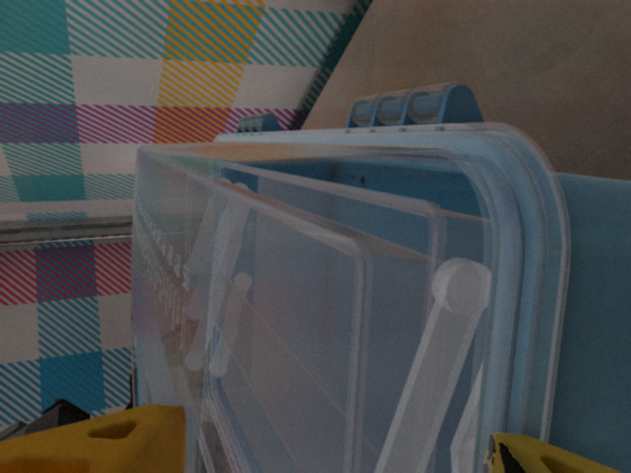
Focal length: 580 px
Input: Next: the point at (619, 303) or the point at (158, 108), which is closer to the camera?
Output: point at (619, 303)
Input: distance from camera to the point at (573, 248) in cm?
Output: 9.6
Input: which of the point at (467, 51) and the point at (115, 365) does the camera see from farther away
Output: point at (115, 365)
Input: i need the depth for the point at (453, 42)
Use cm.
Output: 40.3
